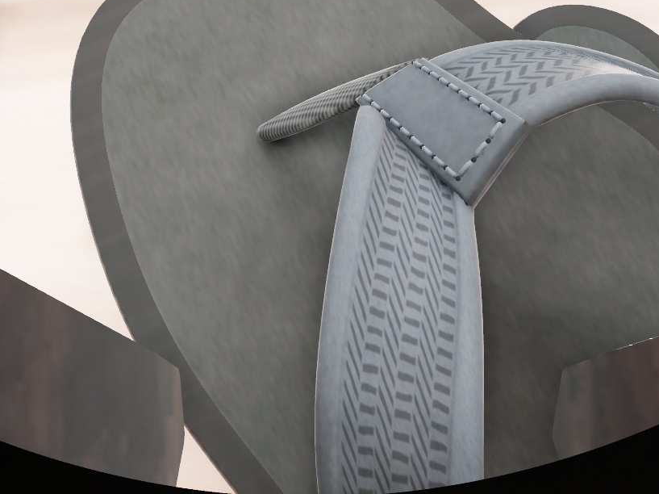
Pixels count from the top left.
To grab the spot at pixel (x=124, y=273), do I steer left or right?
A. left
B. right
A
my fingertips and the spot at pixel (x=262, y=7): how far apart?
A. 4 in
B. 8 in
A
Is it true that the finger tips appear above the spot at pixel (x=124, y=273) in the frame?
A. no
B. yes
A
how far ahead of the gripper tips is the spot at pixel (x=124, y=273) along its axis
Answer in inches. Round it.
2 in
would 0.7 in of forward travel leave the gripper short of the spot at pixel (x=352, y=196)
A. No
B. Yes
B
